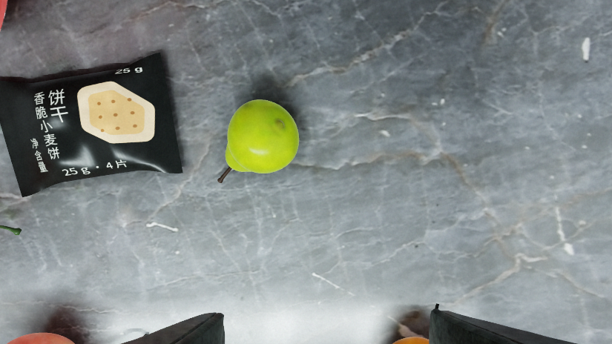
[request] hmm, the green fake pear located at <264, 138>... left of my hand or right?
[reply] Left
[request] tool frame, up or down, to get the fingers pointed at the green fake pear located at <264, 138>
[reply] Up
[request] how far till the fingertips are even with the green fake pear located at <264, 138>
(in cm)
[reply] 7.0 centimeters
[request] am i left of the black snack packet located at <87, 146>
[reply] No
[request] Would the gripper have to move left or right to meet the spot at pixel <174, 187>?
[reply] Left
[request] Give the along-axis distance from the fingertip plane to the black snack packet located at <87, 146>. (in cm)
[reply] 9.3 centimeters
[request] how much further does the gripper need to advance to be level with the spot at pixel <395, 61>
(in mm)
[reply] 100 millimeters
